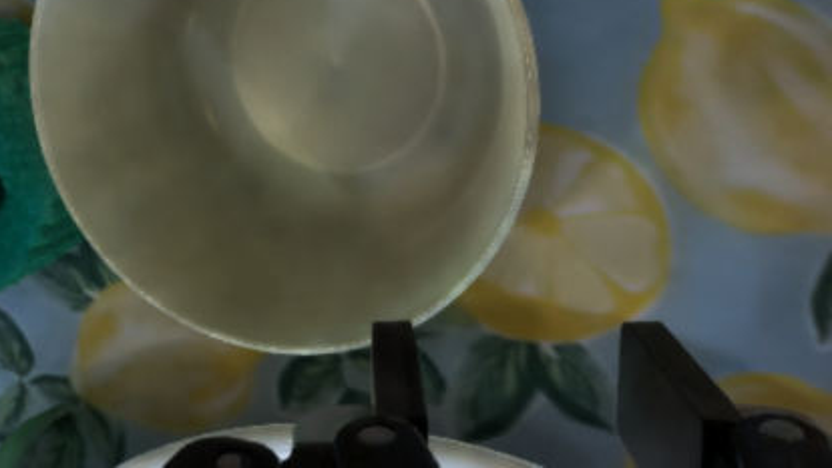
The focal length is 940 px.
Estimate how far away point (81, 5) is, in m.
0.277
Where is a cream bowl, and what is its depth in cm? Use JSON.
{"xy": [306, 143], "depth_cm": 31.5}
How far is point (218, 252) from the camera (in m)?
0.298
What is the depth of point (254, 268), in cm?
29.6
